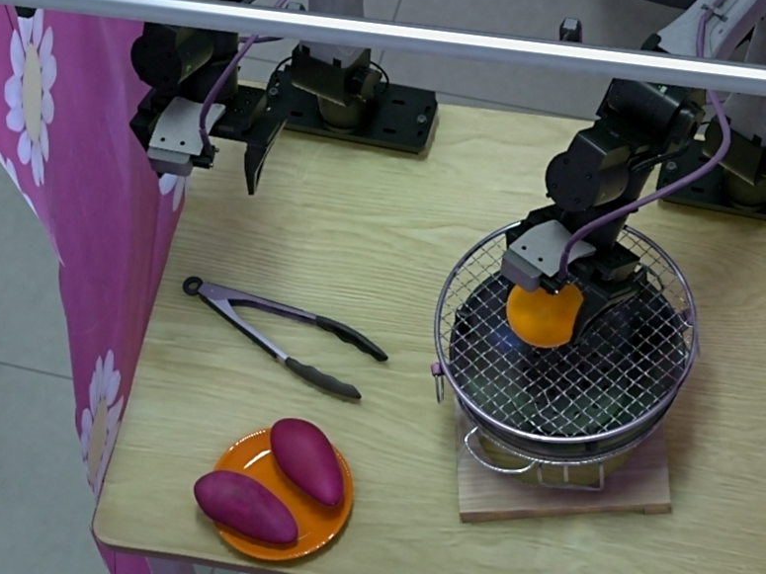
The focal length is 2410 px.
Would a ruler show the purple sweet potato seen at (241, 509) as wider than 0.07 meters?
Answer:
Nope
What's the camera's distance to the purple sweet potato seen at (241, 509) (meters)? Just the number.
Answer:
2.48
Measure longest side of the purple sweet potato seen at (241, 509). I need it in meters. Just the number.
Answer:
0.12
